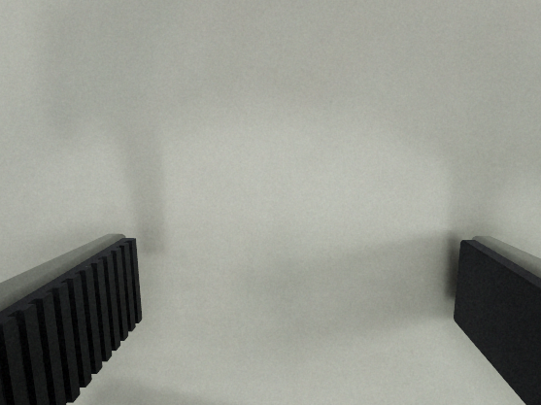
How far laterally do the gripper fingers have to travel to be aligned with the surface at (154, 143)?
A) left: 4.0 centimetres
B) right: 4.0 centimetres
A
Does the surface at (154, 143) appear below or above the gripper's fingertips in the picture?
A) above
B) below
A
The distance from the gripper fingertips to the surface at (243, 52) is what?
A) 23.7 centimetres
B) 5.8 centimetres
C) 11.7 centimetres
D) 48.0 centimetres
B
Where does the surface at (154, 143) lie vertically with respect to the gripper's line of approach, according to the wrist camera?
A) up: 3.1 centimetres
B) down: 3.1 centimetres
A
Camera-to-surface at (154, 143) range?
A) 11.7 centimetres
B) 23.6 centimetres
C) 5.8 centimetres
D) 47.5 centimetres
A
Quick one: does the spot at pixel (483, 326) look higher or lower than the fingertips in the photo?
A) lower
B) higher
A
